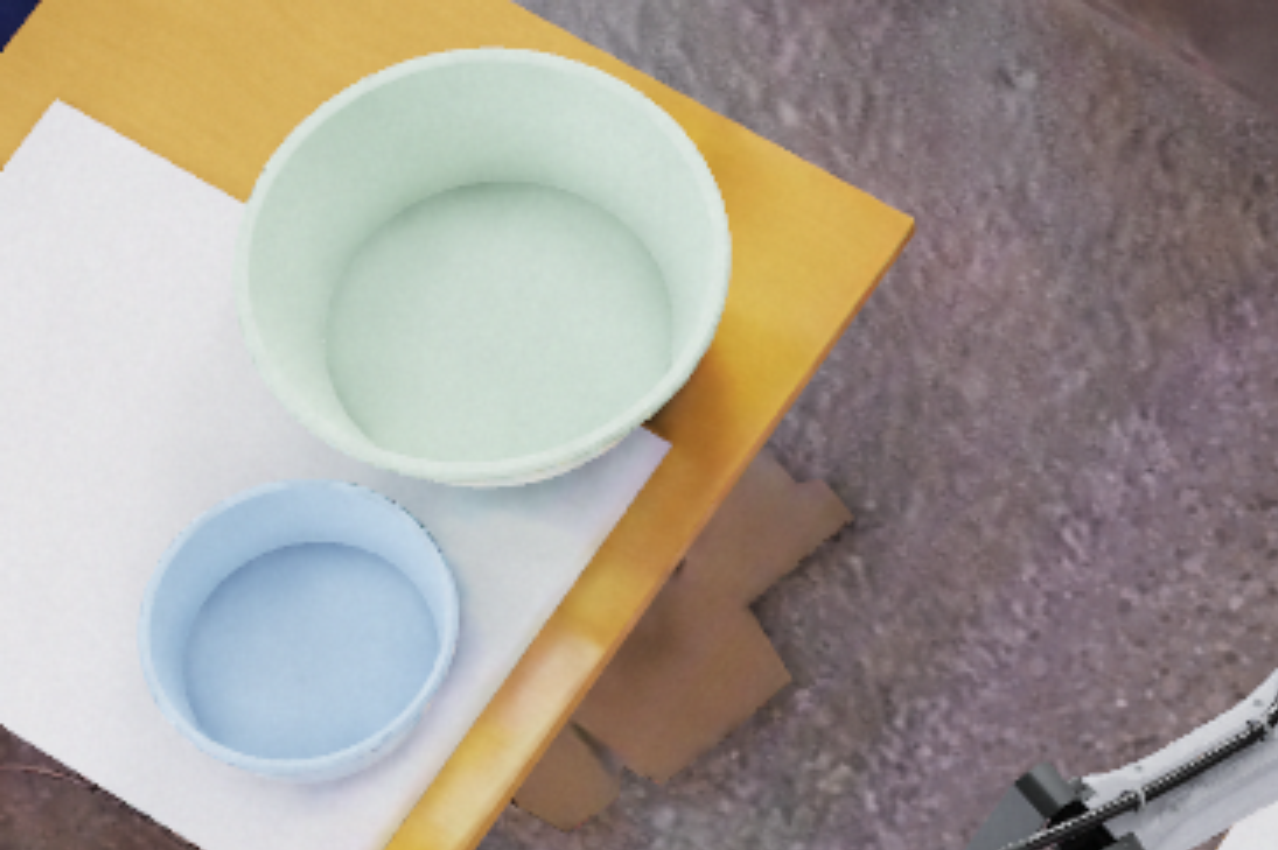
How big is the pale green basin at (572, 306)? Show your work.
Physical size ~ 31.5 cm
Opposite edges: (313, 433), (649, 98)
Size in pixels = sqrt((649 - 313)**2 + (433 - 98)**2) = 474 px
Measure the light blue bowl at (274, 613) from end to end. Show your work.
Physical size ~ 20.7 cm
Opposite edges: (228, 765), (367, 488)
Size in pixels = sqrt((367 - 228)**2 + (765 - 488)**2) = 310 px
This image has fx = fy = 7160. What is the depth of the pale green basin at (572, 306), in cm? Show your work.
Depth = focal length * physical size / size in pixels = 7160 * 31.5 / 474 = 475.8 cm
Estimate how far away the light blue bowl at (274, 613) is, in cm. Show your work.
Depth = focal length * physical size / size in pixels = 7160 * 20.7 / 310 = 478.1 cm
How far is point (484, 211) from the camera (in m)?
4.713
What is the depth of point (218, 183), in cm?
473.6
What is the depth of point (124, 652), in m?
4.603
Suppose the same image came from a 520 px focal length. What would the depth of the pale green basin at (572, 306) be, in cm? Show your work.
Depth = focal length * physical size / size in pixels = 520 * 31.5 / 474 = 34.6 cm
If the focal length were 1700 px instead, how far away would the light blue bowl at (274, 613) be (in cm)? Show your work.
Depth = focal length * physical size / size in pixels = 1700 * 20.7 / 310 = 113.5 cm
